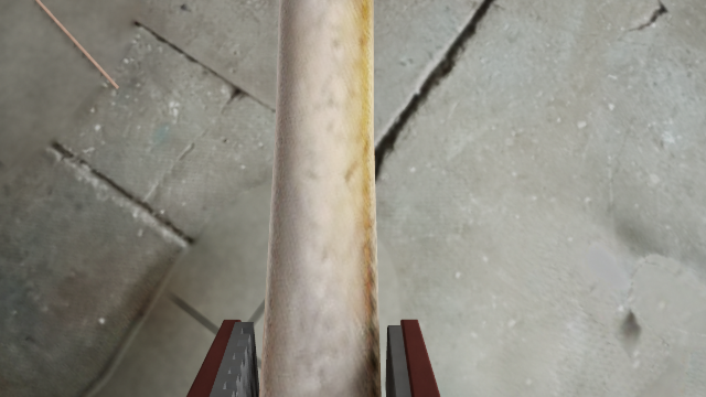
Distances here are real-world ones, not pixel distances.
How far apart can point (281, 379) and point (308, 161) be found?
0.05 meters

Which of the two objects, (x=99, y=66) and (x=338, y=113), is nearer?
(x=338, y=113)

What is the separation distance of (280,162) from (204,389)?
50mm

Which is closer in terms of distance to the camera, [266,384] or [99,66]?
[266,384]

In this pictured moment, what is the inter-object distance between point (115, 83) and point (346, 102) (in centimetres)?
24.4

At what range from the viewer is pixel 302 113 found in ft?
0.38

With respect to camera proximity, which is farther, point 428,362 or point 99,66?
point 99,66

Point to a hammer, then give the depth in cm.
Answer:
(308,217), 10.9 cm

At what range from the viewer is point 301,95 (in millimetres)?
117

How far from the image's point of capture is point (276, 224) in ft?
0.37

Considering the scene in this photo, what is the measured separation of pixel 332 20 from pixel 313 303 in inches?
2.56

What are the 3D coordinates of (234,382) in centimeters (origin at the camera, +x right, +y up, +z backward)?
(-2.2, -3.4, -9.5)

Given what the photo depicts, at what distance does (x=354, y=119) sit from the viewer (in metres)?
0.12

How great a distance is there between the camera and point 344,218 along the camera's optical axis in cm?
11.0

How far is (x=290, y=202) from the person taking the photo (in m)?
0.11

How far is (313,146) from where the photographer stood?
0.371ft

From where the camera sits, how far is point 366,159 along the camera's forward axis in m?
0.12

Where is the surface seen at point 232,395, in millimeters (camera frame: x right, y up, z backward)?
(-22, -35, -92)
